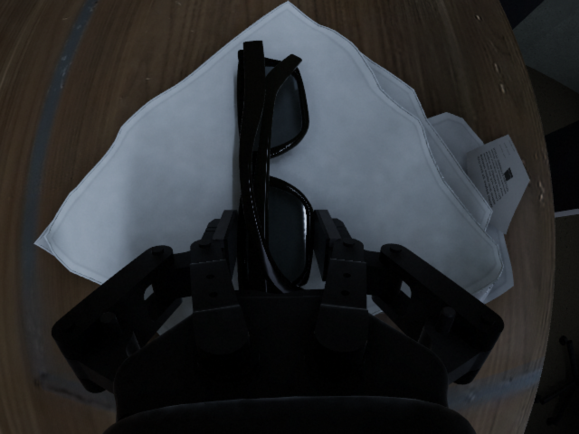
Question: In terms of distance from the camera, does the spot at pixel (166, 276) exceed the spot at pixel (324, 65)? True or false?
Answer: false

Question: In terms of distance from the camera, does the spot at pixel (45, 329) exceed the spot at pixel (162, 349)? True or false?
Answer: true

Question: Please compute the straight-line distance between the spot at pixel (335, 201) and the black glasses at pixel (284, 229).
Answer: 4 centimetres

Question: What's the camera depth reading for the black glasses at pixel (284, 229)?
Answer: 16 centimetres

Question: I need the actual distance from the spot at pixel (324, 65) to the spot at pixel (162, 349), not the on-screen one.
Answer: 18 centimetres

Question: the depth at the spot at pixel (335, 201)?
Answer: 17 centimetres

Question: Between the spot at pixel (50, 287) and the spot at pixel (45, 329), how far is it?
Answer: 4 centimetres

